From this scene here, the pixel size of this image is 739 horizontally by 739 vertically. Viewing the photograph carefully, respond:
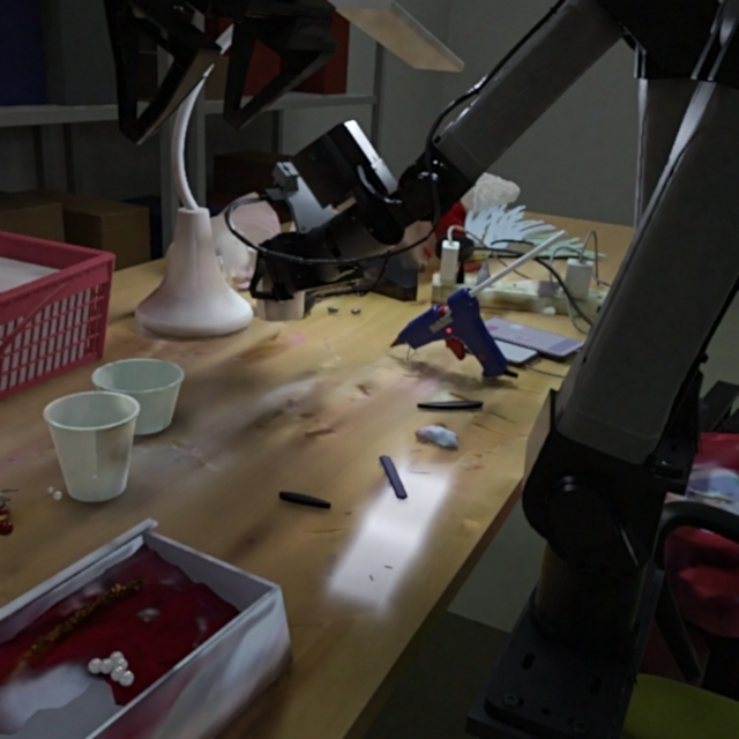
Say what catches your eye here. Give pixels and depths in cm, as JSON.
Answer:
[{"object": "pale strips", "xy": [505, 237], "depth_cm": 163.6}, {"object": "blue hot glue gun", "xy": [457, 318], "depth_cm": 95.6}, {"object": "desk lamp", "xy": [202, 297], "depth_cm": 105.1}, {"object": "tub", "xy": [103, 437], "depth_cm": 63.9}]

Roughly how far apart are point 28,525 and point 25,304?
10.04 inches

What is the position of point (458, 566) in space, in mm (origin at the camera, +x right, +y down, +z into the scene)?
(68, 149, 617)

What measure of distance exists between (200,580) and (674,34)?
563 mm

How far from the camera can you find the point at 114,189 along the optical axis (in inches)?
92.73

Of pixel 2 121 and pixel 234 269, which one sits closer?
pixel 234 269

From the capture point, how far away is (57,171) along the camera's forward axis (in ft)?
7.06

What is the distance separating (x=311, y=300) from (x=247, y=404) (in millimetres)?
324

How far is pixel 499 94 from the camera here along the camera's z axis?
73.1 cm

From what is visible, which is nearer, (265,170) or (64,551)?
(64,551)

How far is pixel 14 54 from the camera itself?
1.54 m

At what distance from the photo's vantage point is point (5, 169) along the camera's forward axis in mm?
2004

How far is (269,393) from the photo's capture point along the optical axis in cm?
89.8

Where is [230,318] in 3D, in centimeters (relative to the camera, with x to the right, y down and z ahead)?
(-18.0, -6.7, 105.8)

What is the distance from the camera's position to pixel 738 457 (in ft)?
4.95

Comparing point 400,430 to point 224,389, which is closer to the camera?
point 400,430

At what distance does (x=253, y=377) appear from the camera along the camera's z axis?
0.94m

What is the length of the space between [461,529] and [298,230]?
368 millimetres
